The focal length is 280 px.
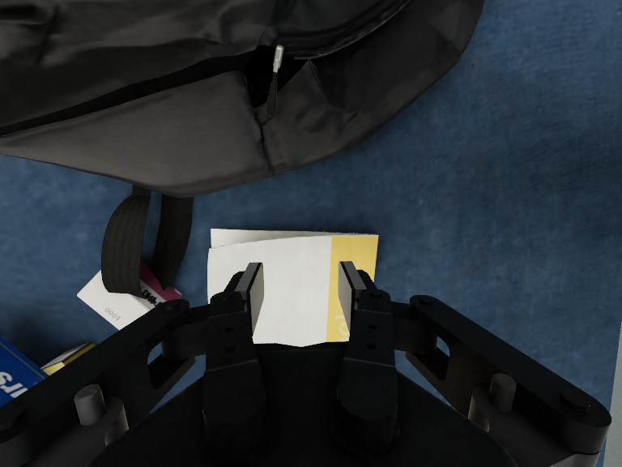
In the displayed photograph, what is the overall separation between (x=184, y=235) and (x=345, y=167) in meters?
0.15

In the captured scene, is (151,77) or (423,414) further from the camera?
(151,77)

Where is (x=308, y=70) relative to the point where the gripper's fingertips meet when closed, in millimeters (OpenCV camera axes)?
(4, -124, 17)

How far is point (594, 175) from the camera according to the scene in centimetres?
25.5

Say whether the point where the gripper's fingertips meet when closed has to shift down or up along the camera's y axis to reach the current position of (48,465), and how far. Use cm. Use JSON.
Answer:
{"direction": "down", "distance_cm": 2.1}

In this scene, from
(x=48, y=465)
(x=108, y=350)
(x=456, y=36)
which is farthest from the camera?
(x=456, y=36)

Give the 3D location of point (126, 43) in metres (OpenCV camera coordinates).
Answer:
(-0.099, -0.102, 0.150)

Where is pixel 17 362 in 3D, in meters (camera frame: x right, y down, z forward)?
(-0.240, 0.105, 0.229)

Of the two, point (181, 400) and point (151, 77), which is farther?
point (151, 77)

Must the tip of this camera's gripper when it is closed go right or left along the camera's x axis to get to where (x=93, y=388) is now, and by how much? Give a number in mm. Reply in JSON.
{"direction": "left", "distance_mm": 46}

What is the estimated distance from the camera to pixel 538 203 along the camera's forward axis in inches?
10.20

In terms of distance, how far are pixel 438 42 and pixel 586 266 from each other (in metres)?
0.26

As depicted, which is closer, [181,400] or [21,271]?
[181,400]

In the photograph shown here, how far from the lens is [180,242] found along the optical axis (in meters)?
0.25

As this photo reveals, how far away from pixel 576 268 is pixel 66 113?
16.90 inches

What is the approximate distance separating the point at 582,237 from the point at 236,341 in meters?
0.34

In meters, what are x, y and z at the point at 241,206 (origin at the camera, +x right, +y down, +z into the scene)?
(-0.061, -0.024, 0.247)

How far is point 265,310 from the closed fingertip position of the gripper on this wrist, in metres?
0.10

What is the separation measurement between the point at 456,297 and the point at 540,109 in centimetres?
18.2

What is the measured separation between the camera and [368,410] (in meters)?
0.05

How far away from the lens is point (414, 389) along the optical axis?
68 mm

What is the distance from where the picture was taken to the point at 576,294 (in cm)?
28.5

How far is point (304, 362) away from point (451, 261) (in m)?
0.24

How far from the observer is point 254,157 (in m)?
0.19

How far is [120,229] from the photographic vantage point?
20.2 cm

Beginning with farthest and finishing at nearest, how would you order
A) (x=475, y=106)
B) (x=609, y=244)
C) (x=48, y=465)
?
(x=609, y=244) > (x=475, y=106) > (x=48, y=465)

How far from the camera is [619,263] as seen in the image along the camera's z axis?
10.97 inches
